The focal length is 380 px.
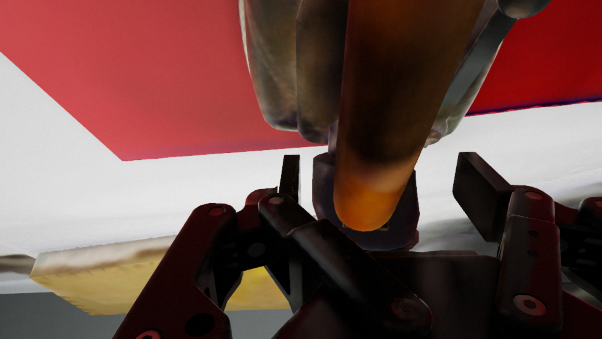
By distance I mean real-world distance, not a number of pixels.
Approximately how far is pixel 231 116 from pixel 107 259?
1.399 feet

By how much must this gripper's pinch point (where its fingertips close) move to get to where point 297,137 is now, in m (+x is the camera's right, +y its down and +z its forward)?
(-0.037, -0.024, 0.128)

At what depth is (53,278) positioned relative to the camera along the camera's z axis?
61.0cm

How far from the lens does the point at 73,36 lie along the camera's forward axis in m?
0.225

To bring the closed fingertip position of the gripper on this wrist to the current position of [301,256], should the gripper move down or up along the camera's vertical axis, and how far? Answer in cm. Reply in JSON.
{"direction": "down", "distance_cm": 2.4}

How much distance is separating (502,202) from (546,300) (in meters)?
0.060

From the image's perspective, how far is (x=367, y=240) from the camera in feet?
0.696

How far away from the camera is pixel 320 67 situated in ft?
0.555

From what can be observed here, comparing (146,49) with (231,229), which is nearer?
(231,229)

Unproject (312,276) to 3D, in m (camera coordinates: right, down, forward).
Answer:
(0.003, 0.029, 0.102)

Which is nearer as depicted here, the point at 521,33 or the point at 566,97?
the point at 521,33

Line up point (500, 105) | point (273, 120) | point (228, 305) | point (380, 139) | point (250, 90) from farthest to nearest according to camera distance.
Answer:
point (228, 305), point (500, 105), point (250, 90), point (273, 120), point (380, 139)

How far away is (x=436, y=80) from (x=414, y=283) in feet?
0.163

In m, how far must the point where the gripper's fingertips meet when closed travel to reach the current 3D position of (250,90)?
0.121

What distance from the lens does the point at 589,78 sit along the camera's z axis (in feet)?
0.844

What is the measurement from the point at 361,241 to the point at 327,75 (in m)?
0.097

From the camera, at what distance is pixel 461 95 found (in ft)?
0.496

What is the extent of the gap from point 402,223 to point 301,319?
0.454 ft

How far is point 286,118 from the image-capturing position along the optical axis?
0.216 m

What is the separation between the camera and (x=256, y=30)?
0.562ft

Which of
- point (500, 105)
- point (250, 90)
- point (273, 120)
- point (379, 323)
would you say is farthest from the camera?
point (500, 105)

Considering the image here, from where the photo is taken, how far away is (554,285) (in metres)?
0.078

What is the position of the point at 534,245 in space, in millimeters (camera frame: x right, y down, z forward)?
(56, 18, 90)

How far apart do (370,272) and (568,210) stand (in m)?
0.081

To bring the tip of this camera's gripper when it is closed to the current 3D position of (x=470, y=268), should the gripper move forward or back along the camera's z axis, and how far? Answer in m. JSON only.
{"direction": "back", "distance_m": 0.079}

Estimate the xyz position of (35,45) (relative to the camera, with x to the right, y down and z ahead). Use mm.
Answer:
(-165, -77, 233)

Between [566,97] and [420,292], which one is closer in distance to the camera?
[420,292]
